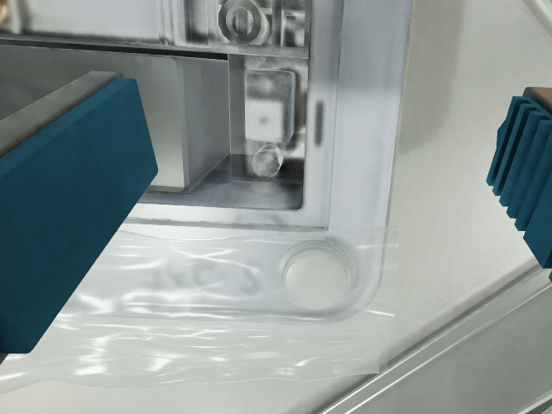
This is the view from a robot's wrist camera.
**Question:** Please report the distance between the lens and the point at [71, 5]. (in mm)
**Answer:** Around 127 mm.

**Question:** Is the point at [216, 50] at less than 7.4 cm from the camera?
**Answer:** No.

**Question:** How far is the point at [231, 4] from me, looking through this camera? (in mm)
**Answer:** The point at [231, 4] sits about 115 mm away.

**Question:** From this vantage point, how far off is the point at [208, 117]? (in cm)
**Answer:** About 15.8 cm from the camera.

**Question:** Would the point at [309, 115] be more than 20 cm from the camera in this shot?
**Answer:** No.

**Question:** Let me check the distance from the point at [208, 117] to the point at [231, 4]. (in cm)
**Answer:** Just about 5.1 cm.

